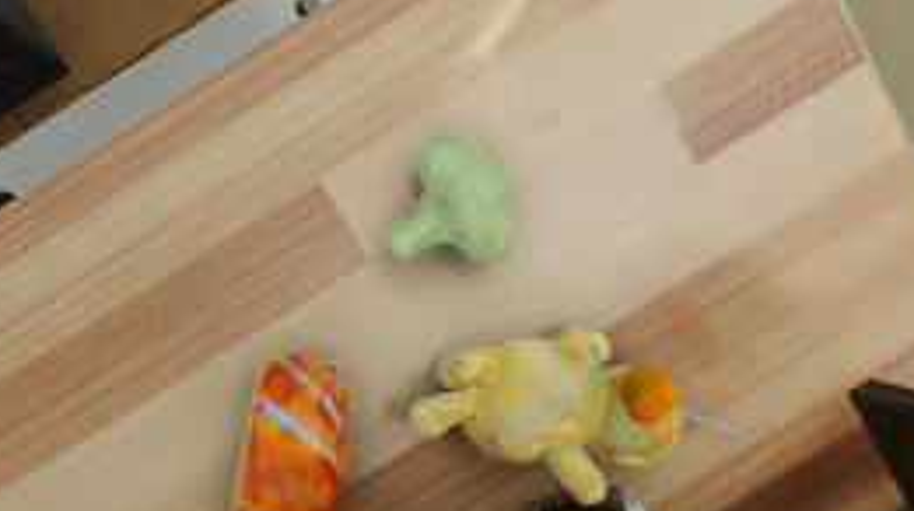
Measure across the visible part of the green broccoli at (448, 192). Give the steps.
Physical size ~ 3.1 cm
Endpoints: (448, 133), (448, 245)
Size in the image = 245 - 133 = 112 px
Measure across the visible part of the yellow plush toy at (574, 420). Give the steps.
Physical size ~ 4.2 cm
Endpoints: (552, 472), (608, 341)
Size in the image = sqrt((608 - 552)**2 + (472 - 341)**2) = 142 px
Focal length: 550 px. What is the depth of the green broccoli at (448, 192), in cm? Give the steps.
Distance = focal length * physical size / size in the image = 550 * 3.1 / 112 = 15.2 cm
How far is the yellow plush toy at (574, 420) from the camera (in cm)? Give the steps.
Distance = focal length * physical size / size in the image = 550 * 4.2 / 142 = 16.3 cm
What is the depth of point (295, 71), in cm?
17.4
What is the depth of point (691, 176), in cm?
18.1
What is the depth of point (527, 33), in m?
0.175
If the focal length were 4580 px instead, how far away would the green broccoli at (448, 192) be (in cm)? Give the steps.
Distance = focal length * physical size / size in the image = 4580 * 3.1 / 112 = 126.8 cm
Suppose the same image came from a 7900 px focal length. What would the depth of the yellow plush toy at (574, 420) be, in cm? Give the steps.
Distance = focal length * physical size / size in the image = 7900 * 4.2 / 142 = 233.7 cm
